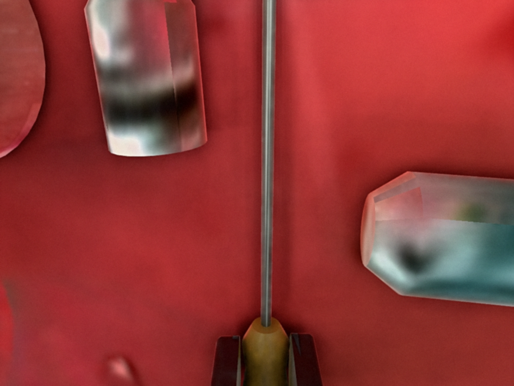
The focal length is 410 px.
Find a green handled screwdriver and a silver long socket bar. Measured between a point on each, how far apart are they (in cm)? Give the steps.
Green handled screwdriver: at (451, 214), depth ≈ 8.0 cm
Silver long socket bar: at (141, 51), depth ≈ 8.0 cm
Gap in the image plane ≈ 6.8 cm
Depth gap = 8.0 - 8.0 = 0.0 cm
Straight-line distance = √(gap in the image plane² + depth gap²) = √(6.8² + 0.0²) = 6.8 cm
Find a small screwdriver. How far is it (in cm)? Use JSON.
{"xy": [266, 336], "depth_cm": 11.2}
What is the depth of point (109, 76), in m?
0.083
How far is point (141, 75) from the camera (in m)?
0.082
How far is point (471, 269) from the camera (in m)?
0.079
